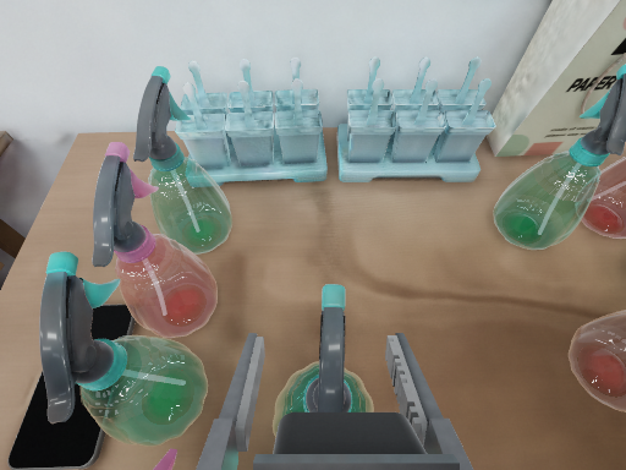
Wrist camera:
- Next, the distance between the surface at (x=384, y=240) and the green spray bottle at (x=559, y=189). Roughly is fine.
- 0.19 metres.
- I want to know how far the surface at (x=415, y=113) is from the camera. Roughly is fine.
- 0.45 metres.
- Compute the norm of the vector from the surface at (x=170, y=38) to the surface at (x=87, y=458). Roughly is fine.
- 0.48 metres.
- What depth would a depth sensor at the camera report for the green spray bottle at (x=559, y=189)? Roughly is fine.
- 0.36 metres.
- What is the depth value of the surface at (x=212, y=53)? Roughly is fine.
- 0.47 metres.
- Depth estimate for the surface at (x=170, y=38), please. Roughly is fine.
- 0.45 metres.
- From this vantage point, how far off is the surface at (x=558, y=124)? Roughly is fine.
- 0.47 metres.
